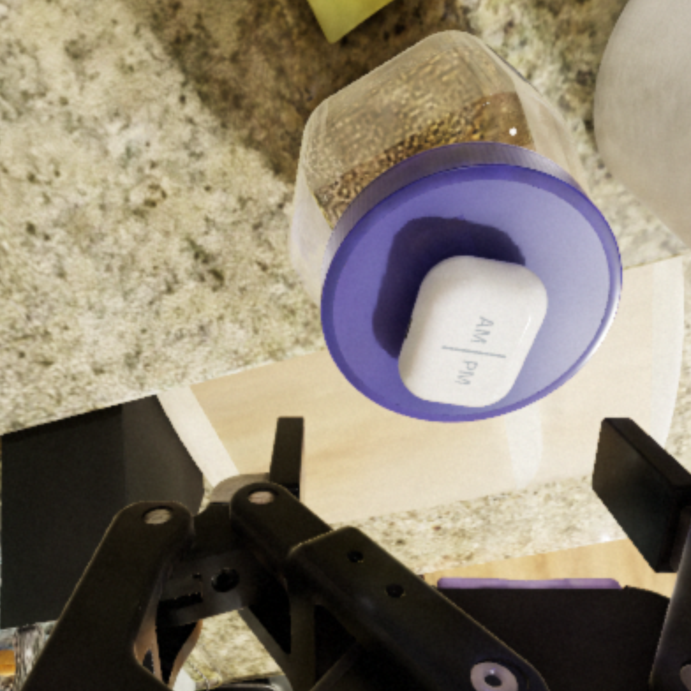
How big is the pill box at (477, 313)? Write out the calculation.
Real size ≈ 5.6 cm
Opposite edges: (449, 403), (495, 261)
Apparent size = √((495 − 449)² + (403 − 261)²) = 149 px
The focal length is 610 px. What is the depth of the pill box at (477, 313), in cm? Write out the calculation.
Depth = focal length × real size ÷ apparent size = 610 × 5.6 ÷ 149 = 22.9 cm
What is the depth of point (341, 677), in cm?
8.0
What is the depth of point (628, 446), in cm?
14.3
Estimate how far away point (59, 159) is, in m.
0.369
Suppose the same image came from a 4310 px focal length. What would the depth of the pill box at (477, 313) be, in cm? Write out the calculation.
Depth = focal length × real size ÷ apparent size = 4310 × 5.6 ÷ 149 = 162.0 cm
